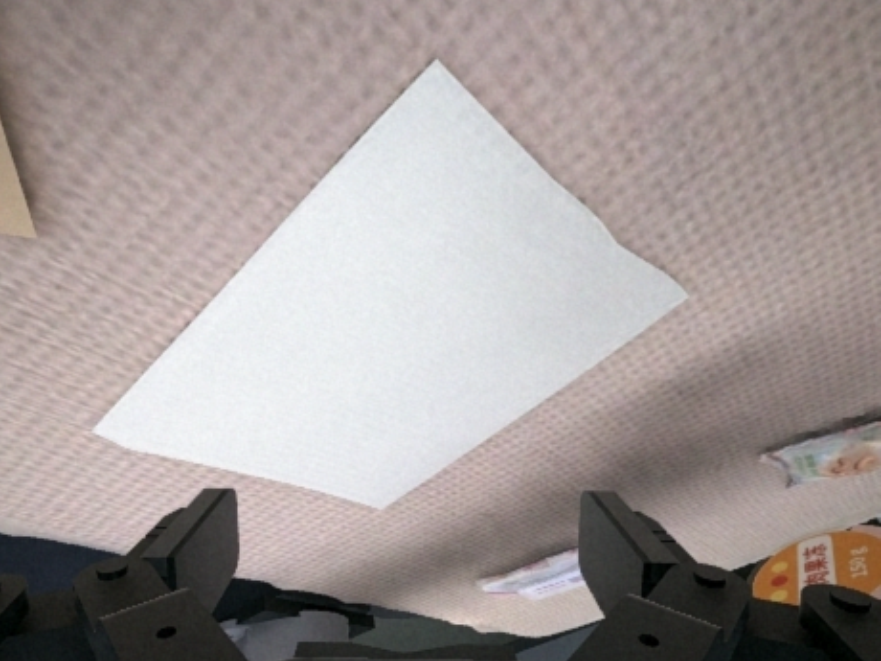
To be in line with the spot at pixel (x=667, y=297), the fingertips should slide 15.1 cm right.
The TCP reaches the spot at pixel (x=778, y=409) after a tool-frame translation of 30.3 cm right, 5.0 cm down and 32.3 cm forward.
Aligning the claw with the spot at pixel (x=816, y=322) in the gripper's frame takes 27.4 cm right and 2.8 cm up.
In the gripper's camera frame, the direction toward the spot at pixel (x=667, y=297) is up.
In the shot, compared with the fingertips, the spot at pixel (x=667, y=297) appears higher.
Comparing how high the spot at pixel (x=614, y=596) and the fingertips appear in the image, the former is lower.
